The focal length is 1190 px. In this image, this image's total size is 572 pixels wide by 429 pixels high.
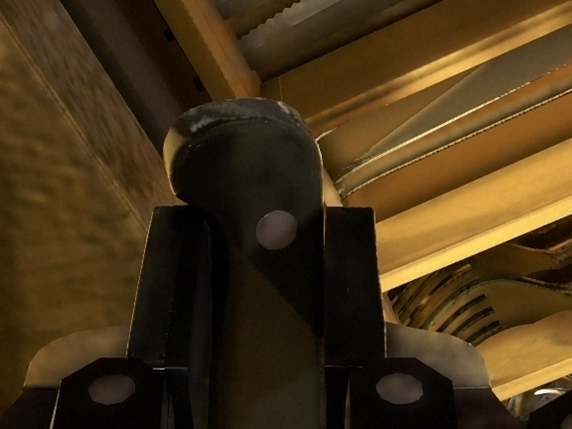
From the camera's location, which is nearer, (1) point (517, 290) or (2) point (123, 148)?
(2) point (123, 148)

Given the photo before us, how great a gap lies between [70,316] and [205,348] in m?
0.099

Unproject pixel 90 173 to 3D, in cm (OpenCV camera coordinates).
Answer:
(-3.7, -0.8, 22.4)

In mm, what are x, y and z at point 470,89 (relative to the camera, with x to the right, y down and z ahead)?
(57, -38, 362)

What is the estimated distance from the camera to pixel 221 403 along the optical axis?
174 millimetres

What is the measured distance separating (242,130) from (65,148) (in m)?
0.074

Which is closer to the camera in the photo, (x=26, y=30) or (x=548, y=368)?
(x=26, y=30)

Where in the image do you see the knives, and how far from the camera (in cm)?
[540,126], 36.8 cm

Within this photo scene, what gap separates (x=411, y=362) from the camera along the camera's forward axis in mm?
130

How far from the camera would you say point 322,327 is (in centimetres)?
17.2

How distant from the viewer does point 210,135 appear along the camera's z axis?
155 millimetres

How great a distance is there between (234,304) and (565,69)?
0.220 metres

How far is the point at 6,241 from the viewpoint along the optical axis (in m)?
0.231

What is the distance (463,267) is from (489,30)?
10.3 cm

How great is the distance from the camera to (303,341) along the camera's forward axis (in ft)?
0.564

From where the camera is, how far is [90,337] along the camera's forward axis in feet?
0.469

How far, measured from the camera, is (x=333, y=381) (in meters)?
0.134

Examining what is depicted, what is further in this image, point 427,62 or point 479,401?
point 427,62
